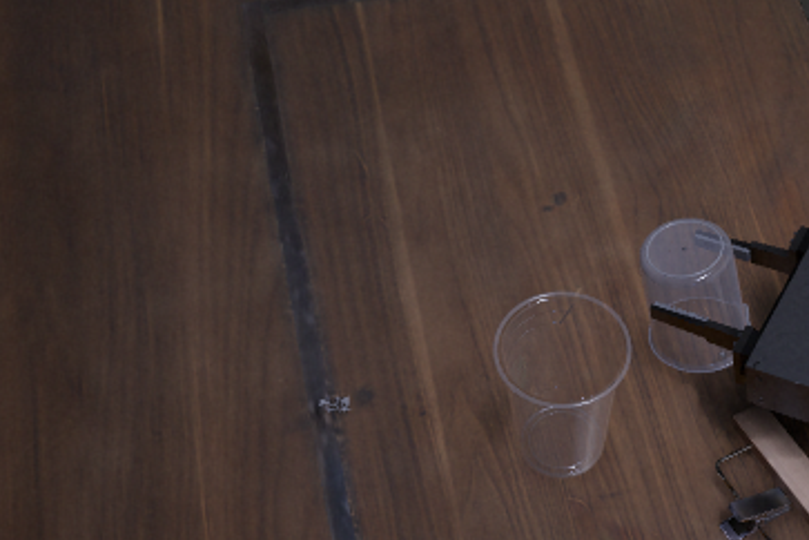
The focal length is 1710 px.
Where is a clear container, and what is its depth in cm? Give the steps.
Pixel: (569, 338)
Opposite edges: (506, 384), (617, 384)
Apparent size = 617 − 506 = 111 px
Real size ≈ 7.4 cm
Distance = focal length × real size ÷ apparent size = 1710 × 7.4 ÷ 111 = 114.0 cm
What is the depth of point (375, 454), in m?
1.238
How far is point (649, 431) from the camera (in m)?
1.254
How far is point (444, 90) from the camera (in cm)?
146.5
